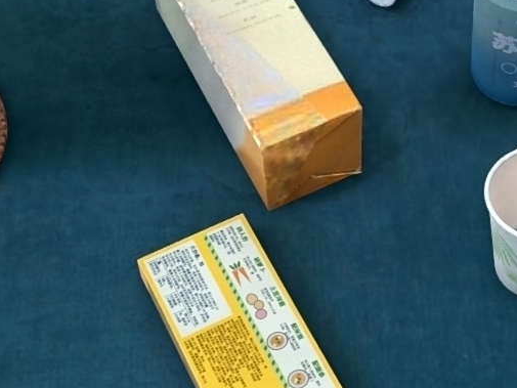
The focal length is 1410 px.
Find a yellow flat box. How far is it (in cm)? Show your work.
Position in the image: (228, 299)
Opposite edges: (179, 353), (290, 298)
Size in pixels = sqrt((290 - 179)^2 + (353 - 298)^2) = 124 px
Actual size: about 7.6 cm
Distance from the camera = focal length * actual size / size in pixels = 1410 * 7.6 / 124 = 86.4 cm
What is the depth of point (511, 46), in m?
0.943
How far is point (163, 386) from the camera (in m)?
0.872
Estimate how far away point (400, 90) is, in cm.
101.2
